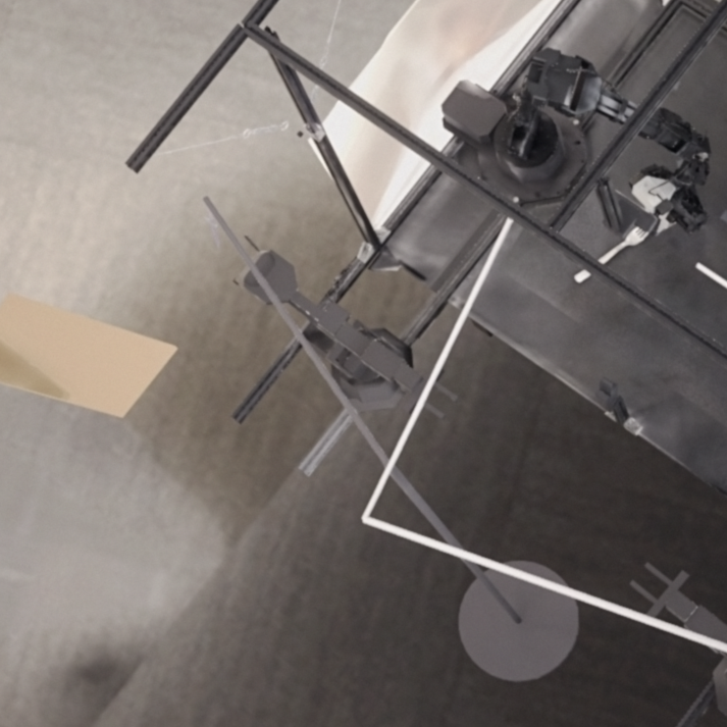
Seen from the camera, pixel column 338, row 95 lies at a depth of 352 centimeters.
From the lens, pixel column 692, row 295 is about 440 centimeters away.
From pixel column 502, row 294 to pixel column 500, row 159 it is 26 centimeters.
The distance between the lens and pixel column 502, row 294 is 448 centimeters.
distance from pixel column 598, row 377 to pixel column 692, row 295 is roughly 24 centimeters
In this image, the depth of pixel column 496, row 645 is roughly 503 centimeters.
